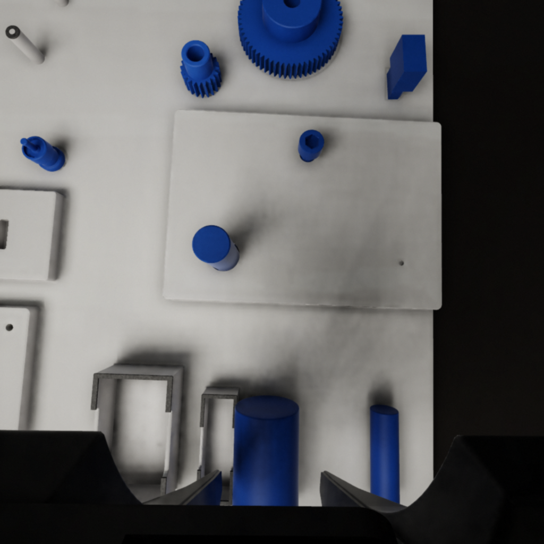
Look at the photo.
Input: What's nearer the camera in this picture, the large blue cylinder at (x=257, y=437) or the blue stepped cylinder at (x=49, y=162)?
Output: the large blue cylinder
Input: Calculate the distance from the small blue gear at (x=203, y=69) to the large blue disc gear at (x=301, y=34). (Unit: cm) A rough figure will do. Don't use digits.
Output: six centimetres
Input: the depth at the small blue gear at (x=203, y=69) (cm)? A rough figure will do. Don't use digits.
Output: seventeen centimetres
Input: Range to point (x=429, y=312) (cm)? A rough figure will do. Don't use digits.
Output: eighteen centimetres
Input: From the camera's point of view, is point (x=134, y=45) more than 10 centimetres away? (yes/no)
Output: yes
